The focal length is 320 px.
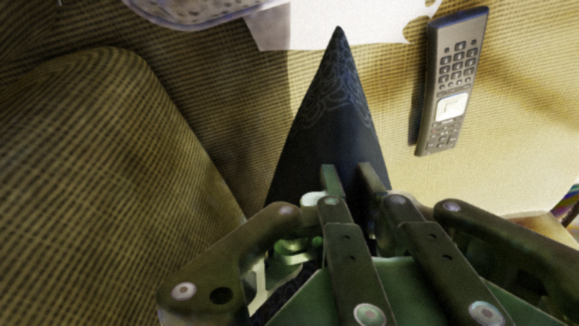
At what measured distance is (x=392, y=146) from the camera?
0.447 metres

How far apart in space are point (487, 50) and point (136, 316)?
41.9cm

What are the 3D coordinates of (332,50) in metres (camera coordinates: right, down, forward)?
(0.029, -0.074, 0.213)

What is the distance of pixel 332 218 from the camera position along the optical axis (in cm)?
11.1

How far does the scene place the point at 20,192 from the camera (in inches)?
7.53

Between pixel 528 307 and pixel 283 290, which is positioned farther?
pixel 283 290

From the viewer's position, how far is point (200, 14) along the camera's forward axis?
17.1 cm

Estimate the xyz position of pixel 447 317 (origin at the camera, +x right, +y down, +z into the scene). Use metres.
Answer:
(0.037, 0.036, 0.075)

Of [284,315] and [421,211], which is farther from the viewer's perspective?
[421,211]

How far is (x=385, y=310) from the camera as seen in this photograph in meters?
0.070

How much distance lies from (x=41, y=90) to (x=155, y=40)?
0.102 metres

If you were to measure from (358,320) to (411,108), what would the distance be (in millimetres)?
370

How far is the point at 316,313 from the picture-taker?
78mm

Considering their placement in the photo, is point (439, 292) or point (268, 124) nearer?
point (439, 292)

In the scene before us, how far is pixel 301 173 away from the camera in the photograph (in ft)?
0.620

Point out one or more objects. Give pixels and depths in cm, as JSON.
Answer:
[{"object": "tv remote", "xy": [450, 60], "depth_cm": 31.6}]

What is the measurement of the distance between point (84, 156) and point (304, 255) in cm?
18.1

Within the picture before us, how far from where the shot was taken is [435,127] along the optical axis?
1.270ft
